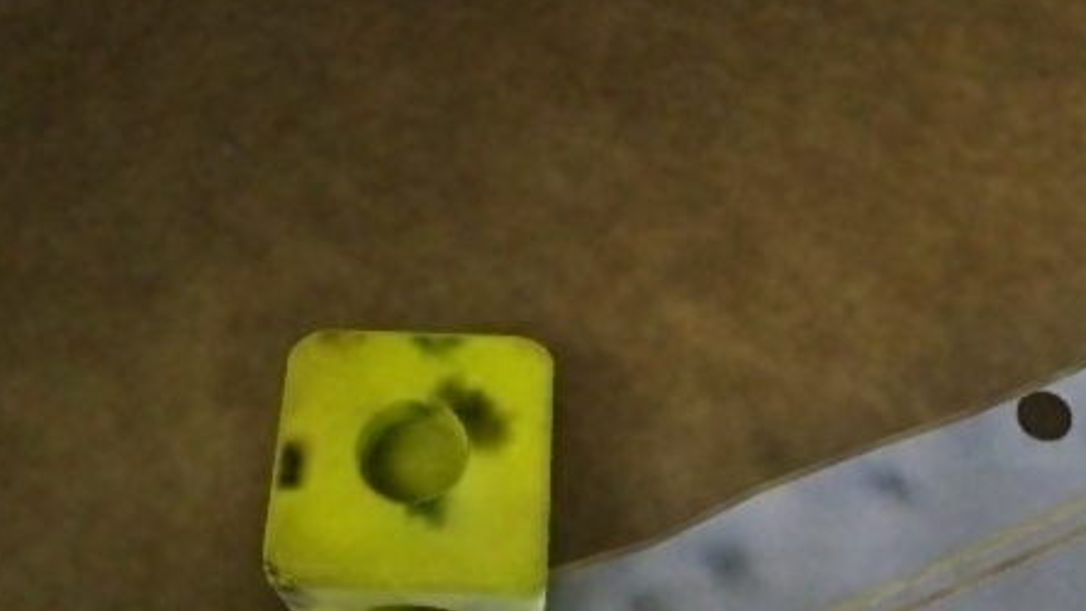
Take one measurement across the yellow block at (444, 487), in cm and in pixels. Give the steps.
Real size ≈ 3.5 cm
Edge pixels: (273, 481), (549, 491)
Size in pixels = √((549 − 273)² + (491 − 481)²) = 276 px
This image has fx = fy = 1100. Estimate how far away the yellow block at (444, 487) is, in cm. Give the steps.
Distance from the camera = focal length × real size / size in pixels = 1100 × 3.5 / 276 = 13.9 cm
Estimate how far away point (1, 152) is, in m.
0.202
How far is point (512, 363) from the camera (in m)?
0.146
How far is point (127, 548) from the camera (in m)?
0.173
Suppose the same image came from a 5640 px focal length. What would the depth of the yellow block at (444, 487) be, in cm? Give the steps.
Distance from the camera = focal length × real size / size in pixels = 5640 × 3.5 / 276 = 71.5 cm
